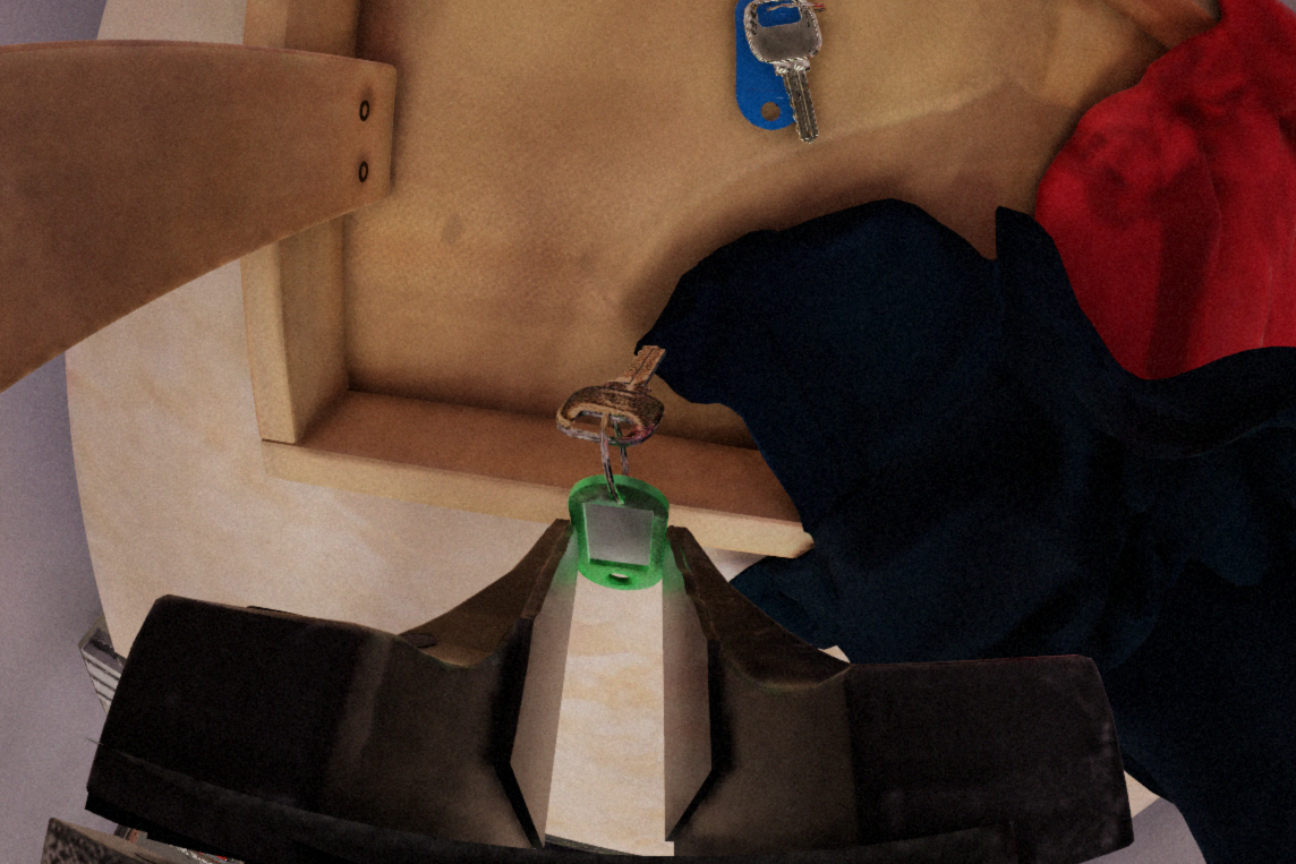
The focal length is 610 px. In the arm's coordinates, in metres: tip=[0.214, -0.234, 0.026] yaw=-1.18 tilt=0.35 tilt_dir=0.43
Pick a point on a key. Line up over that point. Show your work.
Key: pixel (799, 41)
Going straight down, the gripper lands at: (630, 370)
Offset right in the picture ≈ 0.047 m
Offset up in the picture ≈ 0.121 m
Picture right, in the arm's axes = (cos(yaw), sin(yaw)) = (cos(-1.18), sin(-1.18)) = (0.381, -0.925)
Picture up, in the arm's axes = (-sin(yaw), cos(yaw)) = (0.925, 0.381)
Move = offset right * picture right + offset up * picture up = 0.047 * (0.381, -0.925) + 0.121 * (0.925, 0.381) = (0.130, 0.003) m
Target = tip + move = (0.214, -0.234) + (0.130, 0.003) = (0.344, -0.231) m
Length of the move = sqrt(0.130^2 + 0.003^2) = 0.130 m
Lined up before moving (within 0.02 m)? 0.130 >= 0.02, so no
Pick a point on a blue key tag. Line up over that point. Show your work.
Blue key tag: pixel (757, 92)
Going straight down, the gripper lands at: (630, 370)
Offset right in the picture ≈ 0.036 m
Offset up in the picture ≈ 0.102 m
Picture right, in the arm's axes = (cos(yaw), sin(yaw)) = (cos(-1.18), sin(-1.18)) = (0.381, -0.925)
Picture up, in the arm's axes = (-sin(yaw), cos(yaw)) = (0.925, 0.381)
Move = offset right * picture right + offset up * picture up = 0.036 * (0.381, -0.925) + 0.102 * (0.925, 0.381) = (0.108, 0.006) m
Target = tip + move = (0.214, -0.234) + (0.108, 0.006) = (0.322, -0.228) m
Length of the move = sqrt(0.108^2 + 0.006^2) = 0.108 m
Lined up before moving (within 0.02 m)? 0.108 >= 0.02, so no
